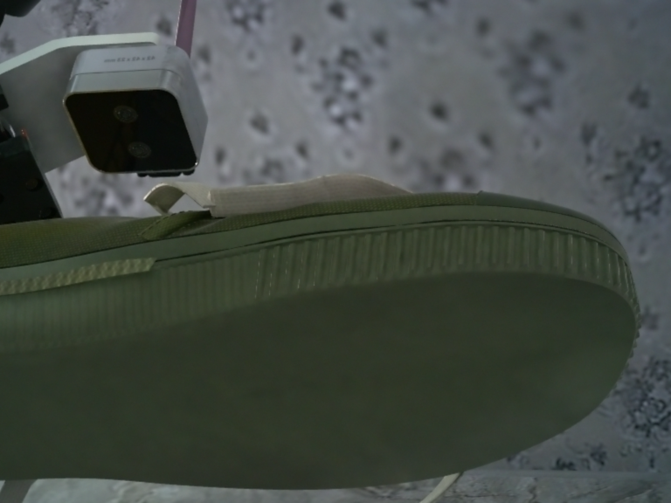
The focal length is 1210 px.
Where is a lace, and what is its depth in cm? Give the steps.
Position in the image: (155, 197)
Edges: (145, 201), (407, 189)
Apparent span = √((407 - 145)² + (201 - 189)²) = 262 px
Real span ≈ 8.1 cm
Distance = focal length · real span / apparent span = 1210 · 8.1 / 262 = 37.4 cm
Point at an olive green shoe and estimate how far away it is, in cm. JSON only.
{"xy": [414, 328], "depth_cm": 33.1}
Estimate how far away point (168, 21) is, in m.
0.768
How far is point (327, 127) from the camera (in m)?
0.748
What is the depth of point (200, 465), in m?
0.381
